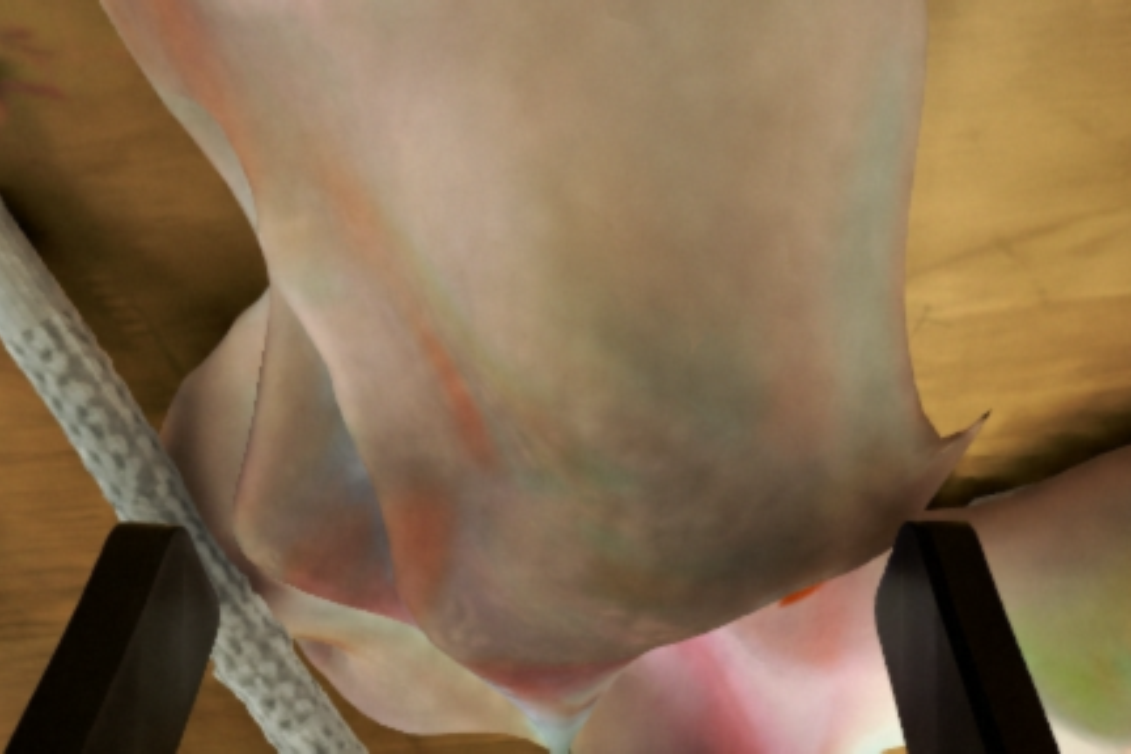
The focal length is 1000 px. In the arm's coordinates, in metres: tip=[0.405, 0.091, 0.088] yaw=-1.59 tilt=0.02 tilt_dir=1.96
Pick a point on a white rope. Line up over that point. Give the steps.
White rope: at (30, 297)
Spot straight below the gripper: (562, 222)
Error right in the picture ~ -0.090 m
Error up in the picture ~ -0.007 m
Picture right, in the arm's axes = (cos(yaw), sin(yaw)) = (cos(-1.59), sin(-1.59)) = (-0.019, -1.000)
Picture up, in the arm's axes = (-sin(yaw), cos(yaw)) = (1.000, -0.019)
Move = error right * picture right + error up * picture up = -0.090 * (-0.019, -1.000) + (-0.007) * (1.000, -0.019) = (-0.005, 0.090) m
Goal = tip + move = (0.405, 0.091) + (-0.005, 0.090) = (0.400, 0.181) m
Length of the move = sqrt((-0.005)**2 + 0.090**2) = 0.090 m
Lined up before the move (within 0.02 m)? 0.090 >= 0.02, so no
